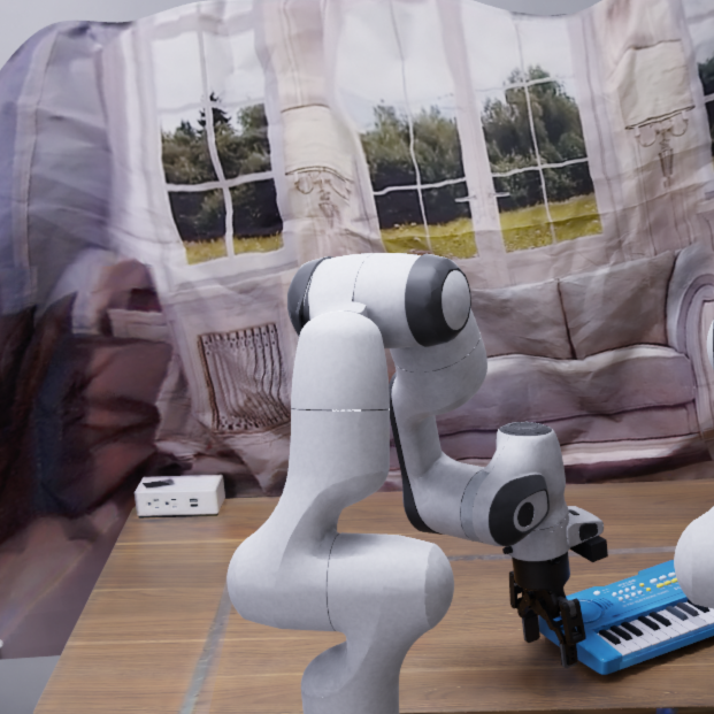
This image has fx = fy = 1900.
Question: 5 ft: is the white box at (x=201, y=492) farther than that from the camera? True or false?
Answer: True

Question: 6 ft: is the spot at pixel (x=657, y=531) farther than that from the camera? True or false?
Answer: True

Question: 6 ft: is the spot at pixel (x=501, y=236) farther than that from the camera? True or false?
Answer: True

